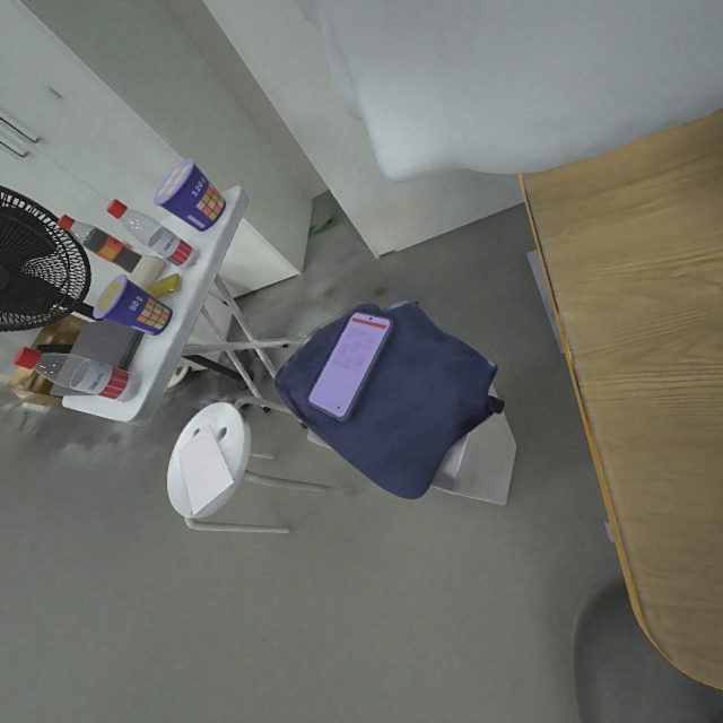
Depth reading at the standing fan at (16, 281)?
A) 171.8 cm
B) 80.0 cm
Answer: B)
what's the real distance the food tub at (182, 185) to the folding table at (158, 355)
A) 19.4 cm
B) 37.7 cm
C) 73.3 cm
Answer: B)
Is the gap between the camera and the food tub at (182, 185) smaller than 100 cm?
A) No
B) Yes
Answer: B)
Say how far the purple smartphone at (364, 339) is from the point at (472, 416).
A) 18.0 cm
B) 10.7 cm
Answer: A)
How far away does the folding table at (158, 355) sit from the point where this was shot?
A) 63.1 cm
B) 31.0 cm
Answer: A)
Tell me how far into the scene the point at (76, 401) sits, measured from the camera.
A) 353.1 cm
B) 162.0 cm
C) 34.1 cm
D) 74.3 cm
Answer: D)
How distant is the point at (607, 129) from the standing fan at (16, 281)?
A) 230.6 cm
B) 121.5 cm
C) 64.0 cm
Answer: B)
